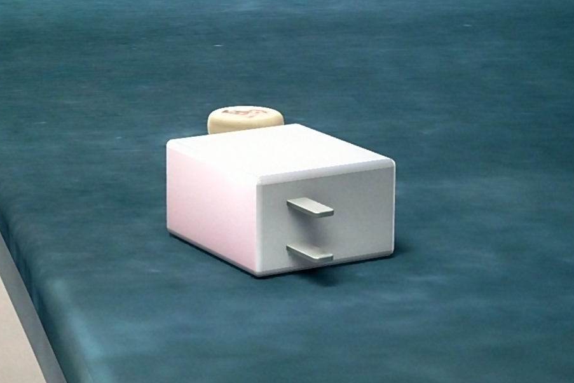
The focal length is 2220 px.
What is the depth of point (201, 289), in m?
0.602
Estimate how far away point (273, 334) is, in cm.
56.5
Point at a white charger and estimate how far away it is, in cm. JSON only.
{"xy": [237, 178], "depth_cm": 61.3}
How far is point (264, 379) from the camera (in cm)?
53.2
